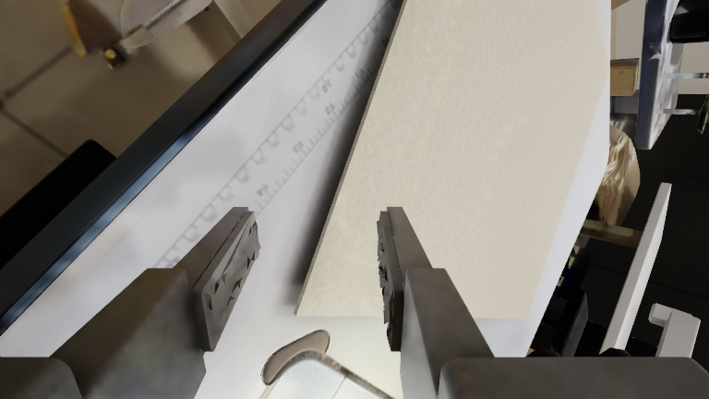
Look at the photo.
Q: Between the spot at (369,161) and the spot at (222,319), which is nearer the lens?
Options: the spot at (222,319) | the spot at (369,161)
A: the spot at (222,319)
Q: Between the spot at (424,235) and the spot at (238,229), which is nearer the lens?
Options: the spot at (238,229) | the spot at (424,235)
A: the spot at (238,229)
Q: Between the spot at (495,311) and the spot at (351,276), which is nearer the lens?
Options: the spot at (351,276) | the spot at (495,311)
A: the spot at (351,276)
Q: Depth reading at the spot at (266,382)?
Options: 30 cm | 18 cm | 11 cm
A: 18 cm
